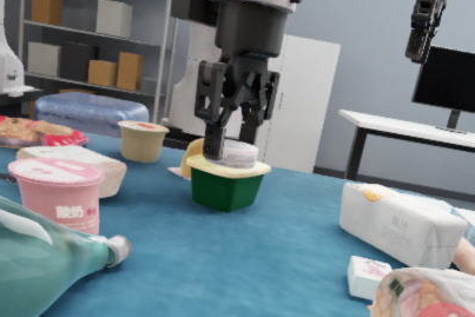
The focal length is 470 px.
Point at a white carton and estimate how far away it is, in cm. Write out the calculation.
Pixel: (417, 224)
Edges: (342, 204), (456, 250)
Size in the image = sqrt((456 - 342)^2 + (250 - 204)^2) = 123 px
True size: about 13.2 cm
Depth = focal length * true size / size in the image = 470 * 13.2 / 123 = 50.4 cm
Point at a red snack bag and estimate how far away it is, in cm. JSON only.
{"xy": [10, 131], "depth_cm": 64.7}
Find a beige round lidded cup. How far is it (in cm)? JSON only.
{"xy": [137, 134], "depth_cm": 68.5}
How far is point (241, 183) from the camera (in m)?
0.535
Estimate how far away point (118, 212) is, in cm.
48.5
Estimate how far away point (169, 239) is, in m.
0.440
